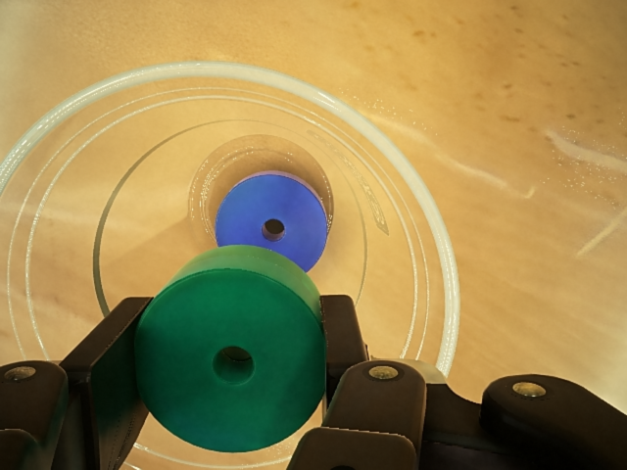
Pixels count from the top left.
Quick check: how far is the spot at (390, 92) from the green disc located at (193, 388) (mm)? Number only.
133
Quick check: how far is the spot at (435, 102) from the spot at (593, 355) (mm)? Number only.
113
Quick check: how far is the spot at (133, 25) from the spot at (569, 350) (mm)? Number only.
195
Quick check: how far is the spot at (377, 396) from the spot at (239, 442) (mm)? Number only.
49
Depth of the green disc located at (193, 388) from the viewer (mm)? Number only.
117
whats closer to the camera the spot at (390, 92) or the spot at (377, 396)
spot at (377, 396)
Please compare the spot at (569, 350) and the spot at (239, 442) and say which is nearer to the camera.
spot at (239, 442)
